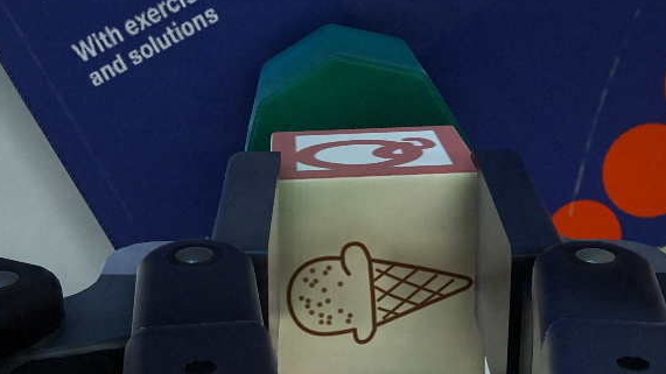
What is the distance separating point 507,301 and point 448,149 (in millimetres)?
41

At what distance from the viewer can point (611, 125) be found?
23.9 cm

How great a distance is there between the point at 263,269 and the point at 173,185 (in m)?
0.12

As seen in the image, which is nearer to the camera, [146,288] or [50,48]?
[146,288]

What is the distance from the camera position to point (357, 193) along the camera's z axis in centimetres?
15.0

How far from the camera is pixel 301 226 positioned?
151mm

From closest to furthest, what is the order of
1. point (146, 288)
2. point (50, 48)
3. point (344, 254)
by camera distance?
1. point (146, 288)
2. point (344, 254)
3. point (50, 48)

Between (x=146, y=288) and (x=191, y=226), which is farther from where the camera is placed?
(x=191, y=226)

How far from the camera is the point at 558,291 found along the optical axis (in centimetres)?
10.6

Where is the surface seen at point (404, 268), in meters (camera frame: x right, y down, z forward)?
(0.010, 0.011, 0.153)

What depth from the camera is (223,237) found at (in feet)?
0.41

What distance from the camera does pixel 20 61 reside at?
0.23 metres

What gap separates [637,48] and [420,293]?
10.6cm

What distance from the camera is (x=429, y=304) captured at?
0.508 feet

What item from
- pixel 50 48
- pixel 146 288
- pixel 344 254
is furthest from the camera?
pixel 50 48

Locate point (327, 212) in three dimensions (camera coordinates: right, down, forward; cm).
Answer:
(-0.1, 0.3, 15.1)

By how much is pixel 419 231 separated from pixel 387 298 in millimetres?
10

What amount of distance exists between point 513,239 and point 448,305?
0.107ft

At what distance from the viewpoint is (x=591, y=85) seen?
0.776 feet

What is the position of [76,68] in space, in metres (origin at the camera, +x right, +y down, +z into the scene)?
(-0.053, -0.025, 0.231)

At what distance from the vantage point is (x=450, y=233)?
5.99 inches

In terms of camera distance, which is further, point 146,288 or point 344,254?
point 344,254
